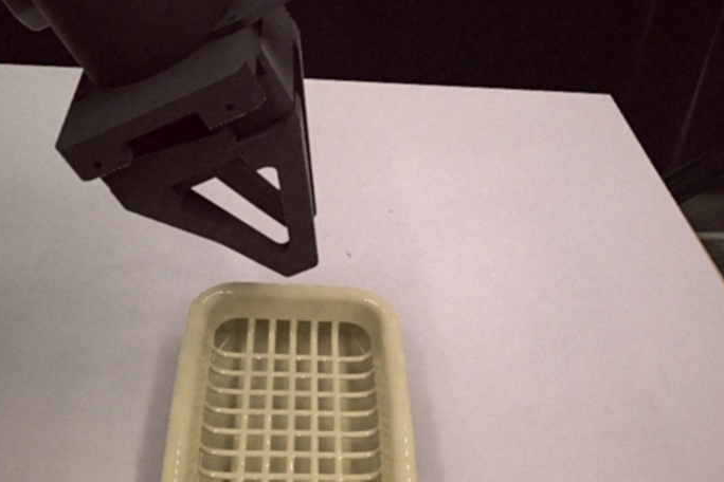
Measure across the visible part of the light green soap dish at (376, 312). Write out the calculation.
Actual span ≈ 8.6 cm
Edges: (175, 381), (407, 381)
Span in pixels = 407 - 175 = 232 px
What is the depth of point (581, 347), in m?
0.422
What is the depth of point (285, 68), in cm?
30.6
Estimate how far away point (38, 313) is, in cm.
39.6
